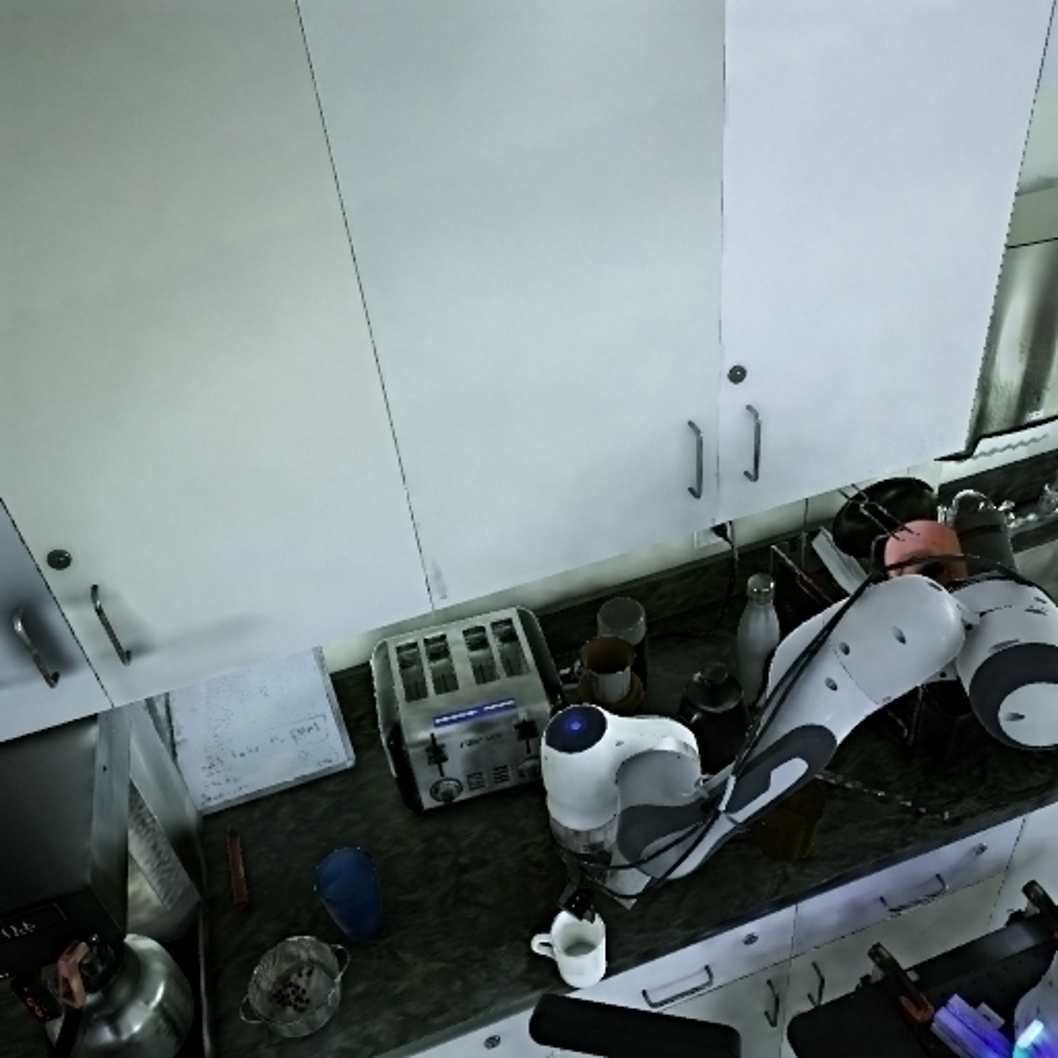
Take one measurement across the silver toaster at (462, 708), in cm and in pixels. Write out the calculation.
True size ≈ 28.7 cm
Edges: (380, 731), (562, 682)
Apparent size = sqrt((562 - 380)^2 + (731 - 682)^2) = 188 px
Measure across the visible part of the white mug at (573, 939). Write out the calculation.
True size ≈ 9.7 cm
Edges: (554, 920), (605, 972)
Apparent size = sqrt((605 - 554)^2 + (972 - 920)^2) = 73 px
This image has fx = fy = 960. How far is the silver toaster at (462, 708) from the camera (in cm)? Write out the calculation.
Depth = focal length * true size / apparent size = 960 * 28.7 / 188 = 146.6 cm
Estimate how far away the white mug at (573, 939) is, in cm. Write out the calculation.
Depth = focal length * true size / apparent size = 960 * 9.7 / 73 = 127.6 cm
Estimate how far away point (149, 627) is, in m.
1.114
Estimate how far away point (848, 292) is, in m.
1.169
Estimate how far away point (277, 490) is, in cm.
106.8
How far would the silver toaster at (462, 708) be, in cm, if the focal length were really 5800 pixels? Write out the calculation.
Depth = focal length * true size / apparent size = 5800 * 28.7 / 188 = 885.4 cm
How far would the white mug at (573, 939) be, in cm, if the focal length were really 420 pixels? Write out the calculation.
Depth = focal length * true size / apparent size = 420 * 9.7 / 73 = 55.8 cm
